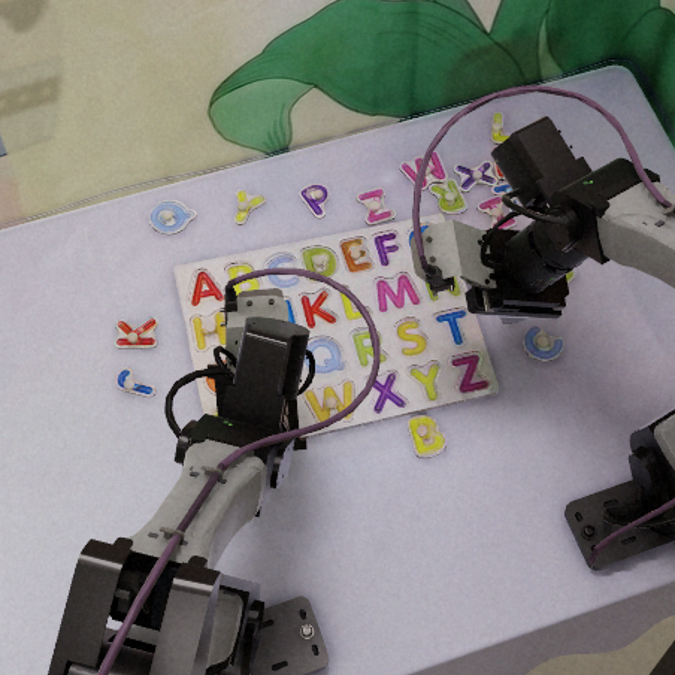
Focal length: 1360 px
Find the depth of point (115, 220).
~1.5 m
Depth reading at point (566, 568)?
~1.3 m
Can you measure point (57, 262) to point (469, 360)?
~0.5 m
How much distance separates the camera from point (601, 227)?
~1.1 m
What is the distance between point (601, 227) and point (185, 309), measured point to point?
~0.5 m
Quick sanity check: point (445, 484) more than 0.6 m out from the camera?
yes
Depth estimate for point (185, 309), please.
~1.4 m
